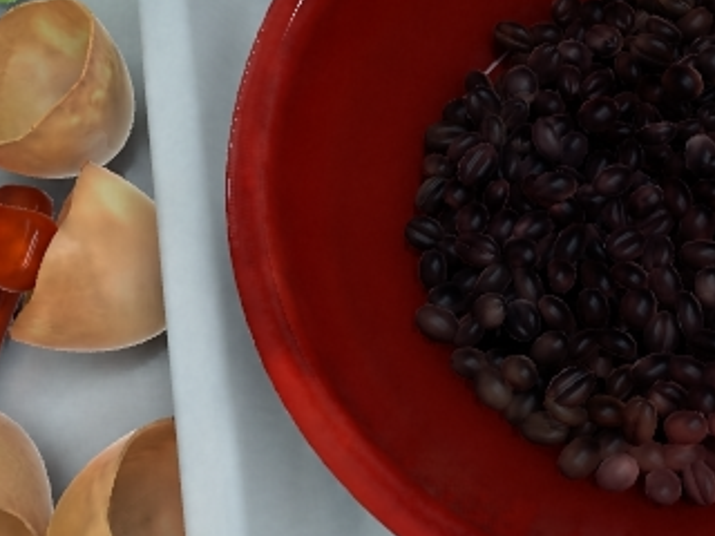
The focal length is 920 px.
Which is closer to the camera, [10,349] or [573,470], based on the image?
[573,470]

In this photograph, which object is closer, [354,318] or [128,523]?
[354,318]

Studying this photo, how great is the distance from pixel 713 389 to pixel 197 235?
0.109 m

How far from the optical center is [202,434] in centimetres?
18.2

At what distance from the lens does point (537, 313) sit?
7.12 inches

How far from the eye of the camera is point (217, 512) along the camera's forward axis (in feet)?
0.579

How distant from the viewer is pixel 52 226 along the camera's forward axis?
0.645ft

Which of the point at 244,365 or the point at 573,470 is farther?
the point at 244,365

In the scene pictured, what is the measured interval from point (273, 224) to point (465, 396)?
2.13 inches

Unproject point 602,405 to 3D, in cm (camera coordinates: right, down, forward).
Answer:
(4.6, 2.6, 17.0)

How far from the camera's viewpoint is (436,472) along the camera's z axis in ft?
0.501

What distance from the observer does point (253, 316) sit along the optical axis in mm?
154

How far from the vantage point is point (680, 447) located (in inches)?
6.60

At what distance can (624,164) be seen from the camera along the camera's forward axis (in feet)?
0.605

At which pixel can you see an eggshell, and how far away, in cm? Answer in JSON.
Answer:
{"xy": [50, 65], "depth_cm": 24.9}

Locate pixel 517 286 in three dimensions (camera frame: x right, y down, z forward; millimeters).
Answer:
(33, 4, 184)

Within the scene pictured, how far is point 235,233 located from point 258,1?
105 mm

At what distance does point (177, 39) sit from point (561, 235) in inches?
3.91
